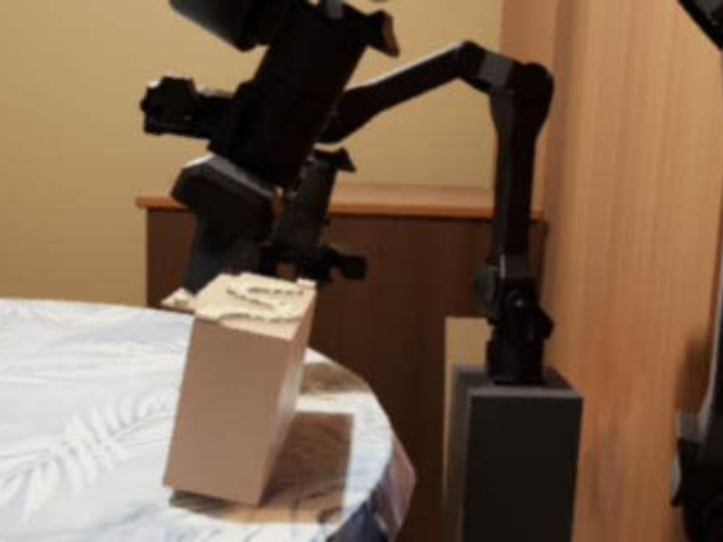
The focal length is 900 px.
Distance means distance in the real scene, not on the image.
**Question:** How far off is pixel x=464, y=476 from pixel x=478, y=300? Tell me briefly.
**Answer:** About 22.2 centimetres apart.

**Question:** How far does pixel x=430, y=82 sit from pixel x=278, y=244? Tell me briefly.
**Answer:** Close to 25.9 centimetres.

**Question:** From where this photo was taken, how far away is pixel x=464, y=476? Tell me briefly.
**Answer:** Looks like 111.3 centimetres.

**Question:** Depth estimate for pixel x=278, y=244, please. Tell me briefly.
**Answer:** 104.2 centimetres from the camera.

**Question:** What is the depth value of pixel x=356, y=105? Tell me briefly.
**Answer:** Roughly 101.4 centimetres.

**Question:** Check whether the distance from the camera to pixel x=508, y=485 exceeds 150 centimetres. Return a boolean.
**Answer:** False

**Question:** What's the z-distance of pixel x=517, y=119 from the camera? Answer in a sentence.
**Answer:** I'd estimate 107.1 centimetres.

